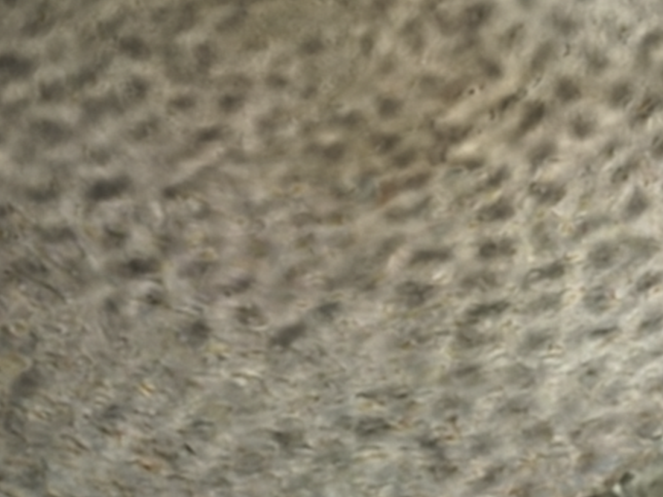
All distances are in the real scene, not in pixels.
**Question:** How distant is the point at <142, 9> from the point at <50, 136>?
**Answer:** around 0.06 m

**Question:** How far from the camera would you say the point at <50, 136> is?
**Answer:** around 1.31 m

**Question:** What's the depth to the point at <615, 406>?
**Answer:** around 1.26 m

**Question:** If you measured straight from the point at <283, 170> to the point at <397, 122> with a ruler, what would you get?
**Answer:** around 0.04 m

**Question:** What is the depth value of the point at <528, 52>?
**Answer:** around 1.34 m

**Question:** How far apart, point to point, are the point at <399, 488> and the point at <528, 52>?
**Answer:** around 0.17 m

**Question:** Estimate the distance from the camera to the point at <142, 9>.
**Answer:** around 1.34 m

